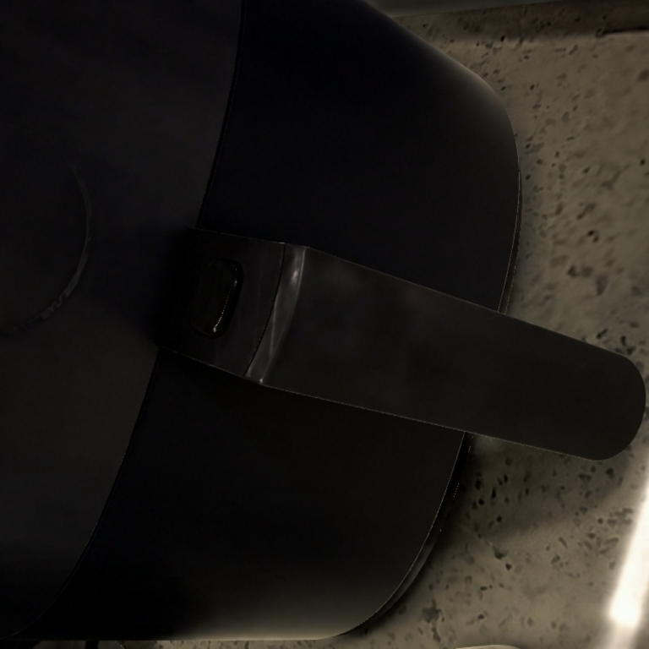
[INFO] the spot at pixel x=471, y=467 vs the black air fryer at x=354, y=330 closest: The black air fryer at x=354, y=330.
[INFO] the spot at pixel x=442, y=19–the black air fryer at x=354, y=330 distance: 10 in.
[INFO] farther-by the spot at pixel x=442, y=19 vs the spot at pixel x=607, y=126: 3 in.
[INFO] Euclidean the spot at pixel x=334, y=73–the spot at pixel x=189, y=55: 2 in.
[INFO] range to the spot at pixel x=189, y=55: 8 in.
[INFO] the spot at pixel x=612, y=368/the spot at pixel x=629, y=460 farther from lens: The spot at pixel x=629, y=460.
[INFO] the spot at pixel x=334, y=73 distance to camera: 10 in.
